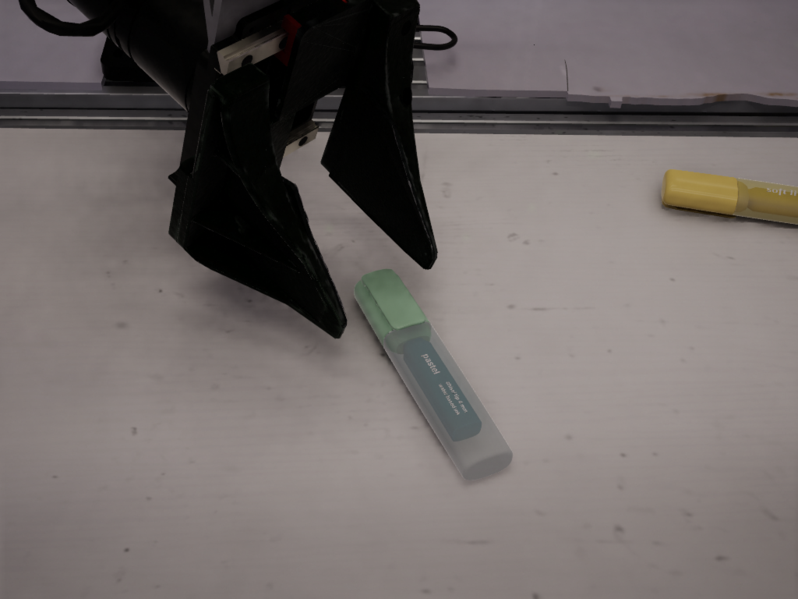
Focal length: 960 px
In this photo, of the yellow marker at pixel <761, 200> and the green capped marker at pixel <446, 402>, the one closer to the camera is the green capped marker.
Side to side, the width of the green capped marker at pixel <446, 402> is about 2.5 cm.
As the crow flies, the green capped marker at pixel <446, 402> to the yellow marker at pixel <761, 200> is 23.9 cm.
